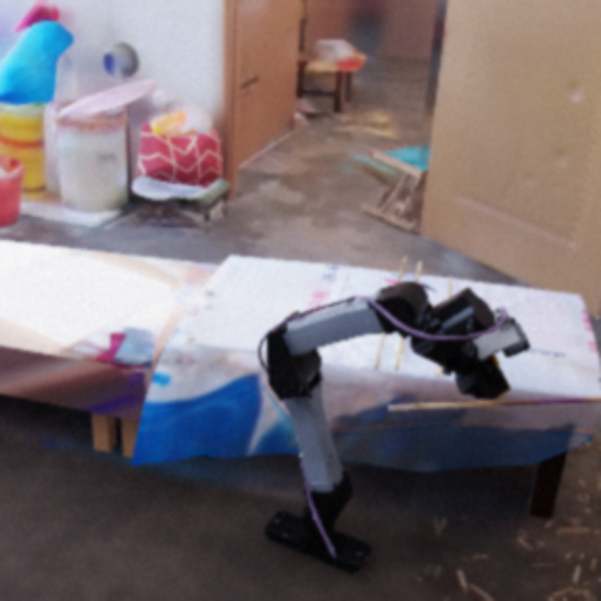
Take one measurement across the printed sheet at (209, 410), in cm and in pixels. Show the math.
Physical size: about 21.8 cm
Edges: (209, 346), (209, 454)
Size in the image = 454 - 346 = 108 px
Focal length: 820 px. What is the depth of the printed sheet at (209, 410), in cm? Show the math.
Depth = focal length * physical size / size in the image = 820 * 21.8 / 108 = 165.5 cm
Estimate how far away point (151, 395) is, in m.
1.61
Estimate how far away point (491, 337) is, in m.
1.30
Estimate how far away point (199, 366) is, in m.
1.63
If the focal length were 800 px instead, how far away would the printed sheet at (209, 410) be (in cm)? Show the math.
Depth = focal length * physical size / size in the image = 800 * 21.8 / 108 = 161.5 cm
